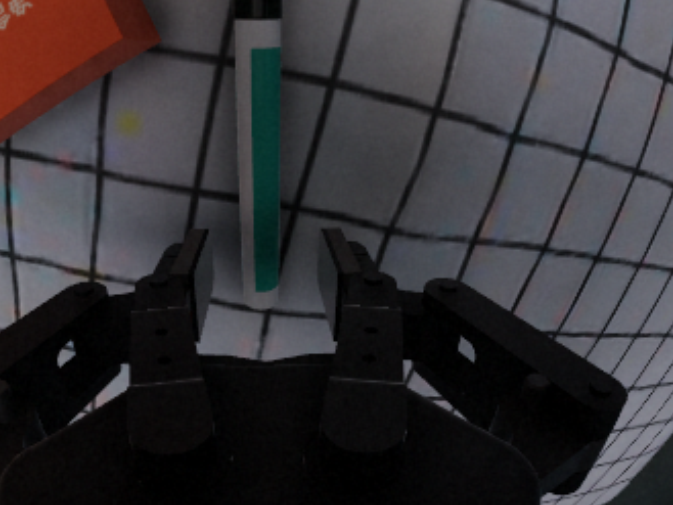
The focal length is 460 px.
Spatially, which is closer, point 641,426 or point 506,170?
point 506,170

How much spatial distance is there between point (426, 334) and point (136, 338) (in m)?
0.069

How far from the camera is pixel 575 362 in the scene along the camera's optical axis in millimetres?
84

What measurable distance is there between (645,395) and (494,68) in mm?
290

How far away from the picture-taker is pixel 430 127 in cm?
16.0

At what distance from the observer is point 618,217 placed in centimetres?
19.8

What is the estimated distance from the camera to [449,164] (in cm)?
16.9

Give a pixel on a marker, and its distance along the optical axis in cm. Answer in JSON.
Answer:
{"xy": [260, 227], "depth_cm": 15.4}

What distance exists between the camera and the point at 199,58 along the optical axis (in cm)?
13.5

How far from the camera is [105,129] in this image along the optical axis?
141mm

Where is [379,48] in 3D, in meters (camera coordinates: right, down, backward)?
(0.016, -0.068, -0.143)

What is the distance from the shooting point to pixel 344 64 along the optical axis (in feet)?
0.473

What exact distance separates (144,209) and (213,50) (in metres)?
0.064

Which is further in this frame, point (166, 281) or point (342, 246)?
point (342, 246)

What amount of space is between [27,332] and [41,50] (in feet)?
0.225

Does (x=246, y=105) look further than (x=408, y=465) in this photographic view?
Yes

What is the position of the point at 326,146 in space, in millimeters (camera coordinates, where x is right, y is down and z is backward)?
(-3, -37, -157)

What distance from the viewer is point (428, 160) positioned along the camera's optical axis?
166 millimetres
